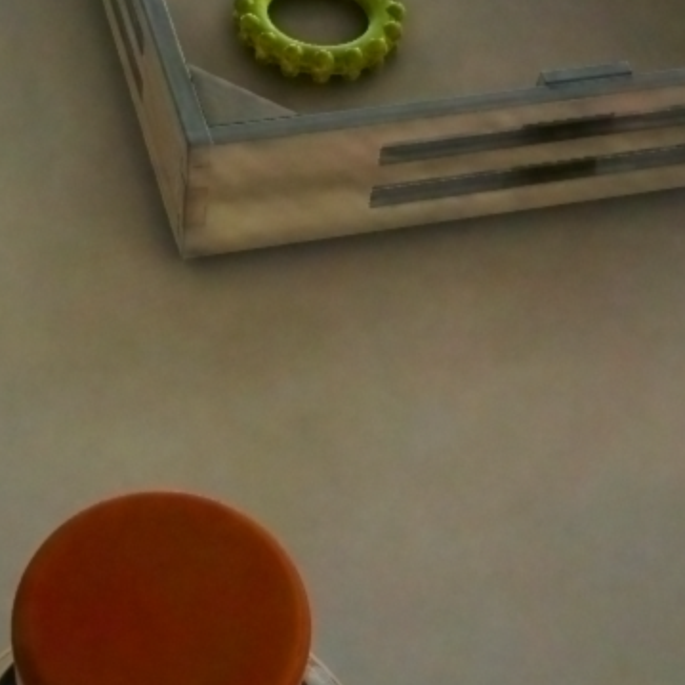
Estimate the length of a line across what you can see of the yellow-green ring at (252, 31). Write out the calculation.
Actual size: about 6.6 cm
Edges: (235, 0), (402, 32)
Size in the image = sqrt((402 - 235)^2 + (32 - 0)^2) = 170 px
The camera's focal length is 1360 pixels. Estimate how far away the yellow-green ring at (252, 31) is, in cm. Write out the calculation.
Depth = focal length * actual size / size in the image = 1360 * 6.6 / 170 = 52.8 cm
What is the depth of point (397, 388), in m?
0.444
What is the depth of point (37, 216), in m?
0.477
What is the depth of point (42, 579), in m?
0.180
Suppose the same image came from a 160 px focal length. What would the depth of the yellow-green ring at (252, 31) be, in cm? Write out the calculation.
Depth = focal length * actual size / size in the image = 160 * 6.6 / 170 = 6.2 cm
